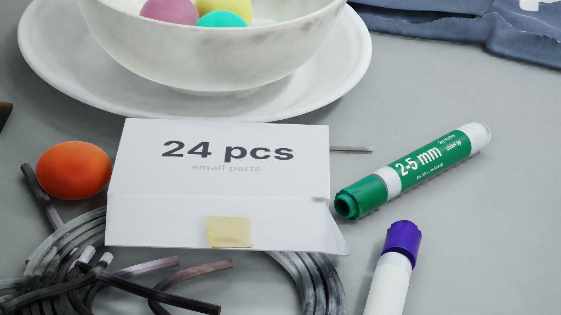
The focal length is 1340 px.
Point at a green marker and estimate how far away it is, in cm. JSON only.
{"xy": [432, 155], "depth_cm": 77.5}
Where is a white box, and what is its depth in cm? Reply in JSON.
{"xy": [157, 164], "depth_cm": 72.0}
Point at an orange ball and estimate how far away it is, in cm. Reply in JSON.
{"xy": [75, 165], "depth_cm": 72.7}
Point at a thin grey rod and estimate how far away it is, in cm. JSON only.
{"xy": [365, 149], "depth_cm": 80.4}
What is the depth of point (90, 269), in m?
0.671
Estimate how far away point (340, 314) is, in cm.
66.0
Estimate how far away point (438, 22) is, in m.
0.929
